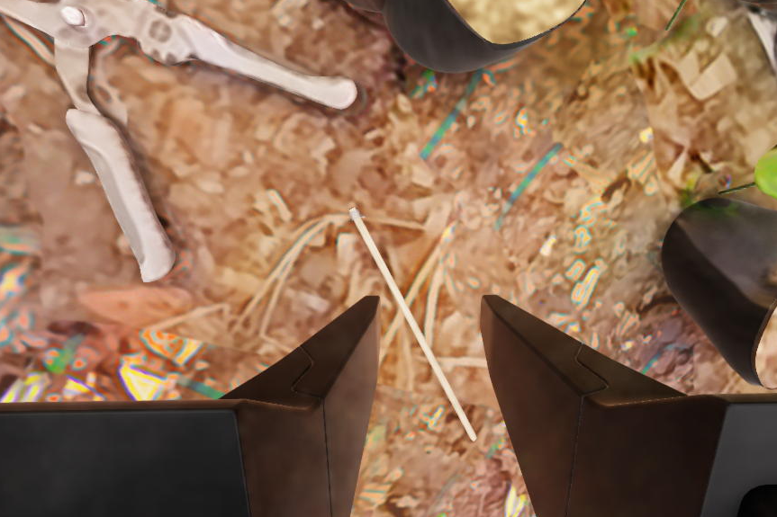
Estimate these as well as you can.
Operator: Does aligning the hand with the pruning shears at pixel [98, 138] involve moving right?
[a] No
[b] Yes
Robot: a
Operator: The point at [543, 59] is the target. How far do I shift sideways and vertically to align?
[a] left 9cm and down 9cm
[b] right 9cm and down 9cm
[c] right 9cm and up 9cm
[d] left 9cm and up 9cm
Robot: c
Operator: Are my finger tips less than 20cm off from the thin wooden stick at pixel [357, 221]?
[a] Yes
[b] No
Robot: a
Operator: how far sideways is the potted plant at pixel [742, 270] from the tool tip
[a] right 20cm
[b] left 20cm
Robot: a
Operator: How far should the hand move laterally to line up with the point at [76, 279]?
[a] left 20cm
[b] right 20cm
Robot: a
